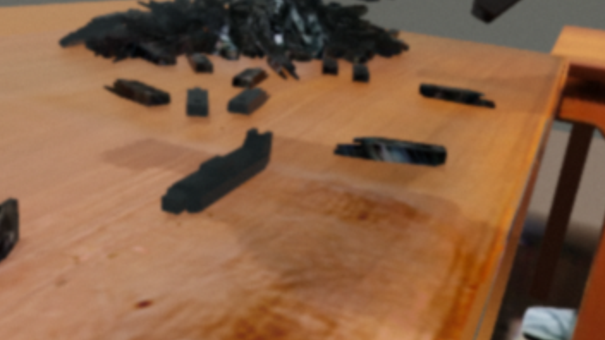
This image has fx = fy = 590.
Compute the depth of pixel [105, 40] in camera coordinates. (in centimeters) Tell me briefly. 47.3 cm, roughly.
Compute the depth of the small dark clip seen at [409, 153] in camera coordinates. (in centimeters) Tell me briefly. 30.1 cm, roughly.
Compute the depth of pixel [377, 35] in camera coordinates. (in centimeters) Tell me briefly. 58.1 cm, roughly.
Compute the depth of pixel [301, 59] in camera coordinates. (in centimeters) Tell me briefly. 51.1 cm, roughly.
